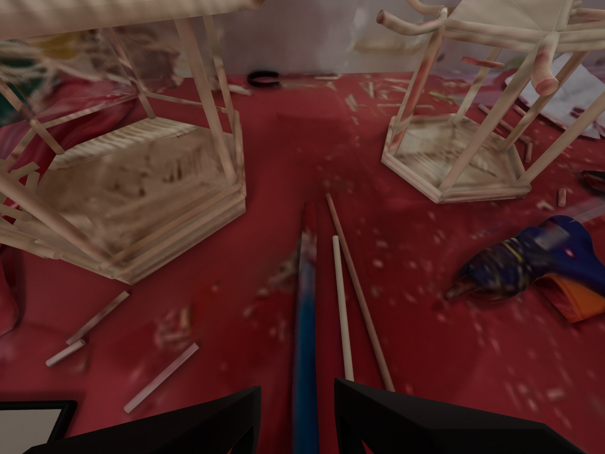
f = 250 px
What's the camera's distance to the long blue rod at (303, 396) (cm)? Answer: 13.2cm
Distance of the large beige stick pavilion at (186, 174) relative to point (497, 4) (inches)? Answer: 10.0in
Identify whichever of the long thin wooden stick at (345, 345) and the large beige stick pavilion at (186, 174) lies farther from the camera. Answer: the large beige stick pavilion
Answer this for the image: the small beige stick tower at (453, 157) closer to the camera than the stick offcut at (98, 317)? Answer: no
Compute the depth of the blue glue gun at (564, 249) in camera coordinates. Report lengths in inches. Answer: 6.9in
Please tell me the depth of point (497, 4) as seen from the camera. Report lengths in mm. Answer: 147mm
